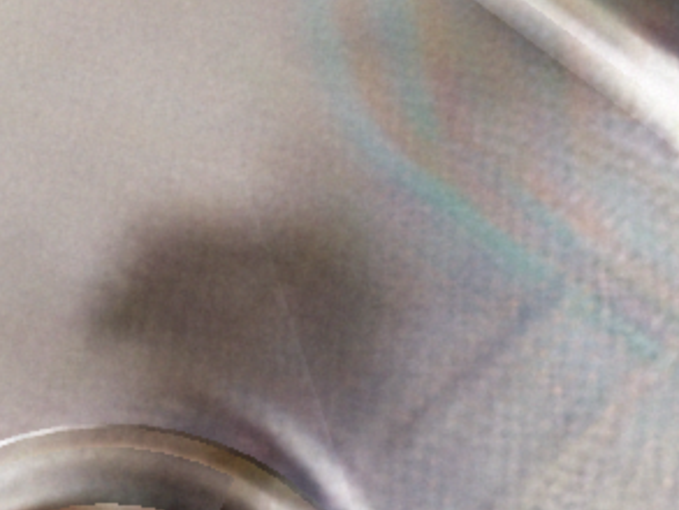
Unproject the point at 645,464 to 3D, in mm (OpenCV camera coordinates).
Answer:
(56, 38, 285)

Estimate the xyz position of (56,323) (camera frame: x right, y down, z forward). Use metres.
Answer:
(-0.054, 0.013, 0.296)

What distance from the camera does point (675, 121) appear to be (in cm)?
32.0

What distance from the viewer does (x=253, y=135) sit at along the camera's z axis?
1.041 ft

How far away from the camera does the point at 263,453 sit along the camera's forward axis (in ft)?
0.93

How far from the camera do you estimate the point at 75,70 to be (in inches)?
12.74

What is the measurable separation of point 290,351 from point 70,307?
43 millimetres

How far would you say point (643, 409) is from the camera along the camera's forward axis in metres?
0.29

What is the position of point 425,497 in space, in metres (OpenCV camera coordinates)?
(0.015, 0.044, 0.281)

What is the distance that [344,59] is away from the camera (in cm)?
32.7

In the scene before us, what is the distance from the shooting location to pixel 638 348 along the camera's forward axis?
0.30m

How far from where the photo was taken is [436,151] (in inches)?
12.46

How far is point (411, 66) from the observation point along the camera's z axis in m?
0.33
